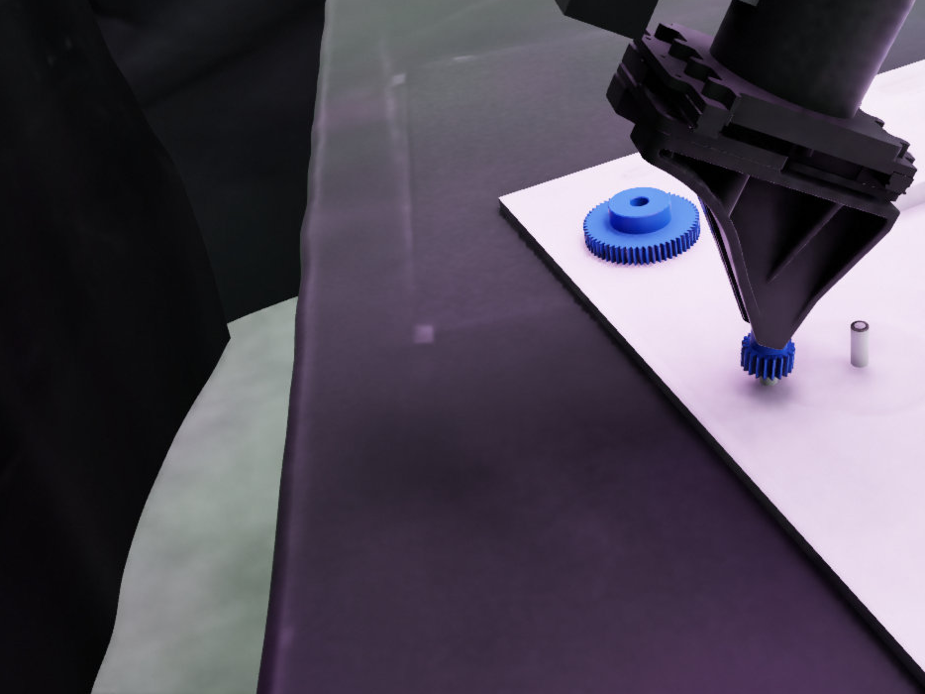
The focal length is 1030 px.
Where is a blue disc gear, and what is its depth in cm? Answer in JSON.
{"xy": [643, 213], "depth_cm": 53.4}
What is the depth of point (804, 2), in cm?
33.6
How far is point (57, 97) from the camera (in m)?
1.42
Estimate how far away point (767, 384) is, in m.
0.43
